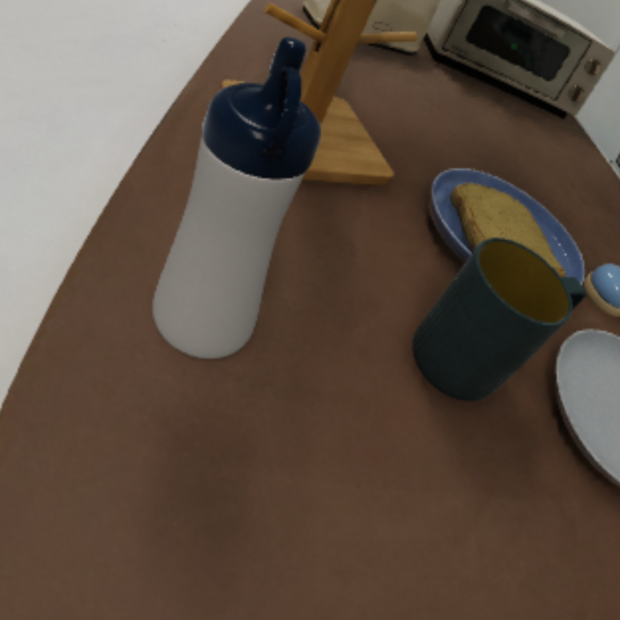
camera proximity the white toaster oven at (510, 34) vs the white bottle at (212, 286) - the white bottle
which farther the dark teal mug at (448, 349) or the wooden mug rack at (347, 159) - the wooden mug rack
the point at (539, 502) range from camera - 32.5 cm
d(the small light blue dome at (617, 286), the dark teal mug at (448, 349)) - 29.4 cm
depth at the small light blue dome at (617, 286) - 49.5 cm
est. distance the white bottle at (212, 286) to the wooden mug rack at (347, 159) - 28.5 cm
